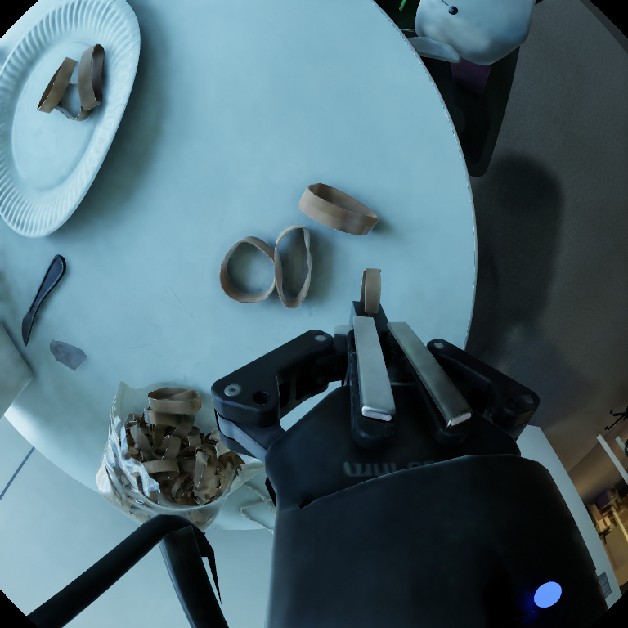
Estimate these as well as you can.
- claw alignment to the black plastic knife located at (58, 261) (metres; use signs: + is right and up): (-0.267, +0.039)
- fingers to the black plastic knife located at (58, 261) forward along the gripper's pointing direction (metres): 0.030
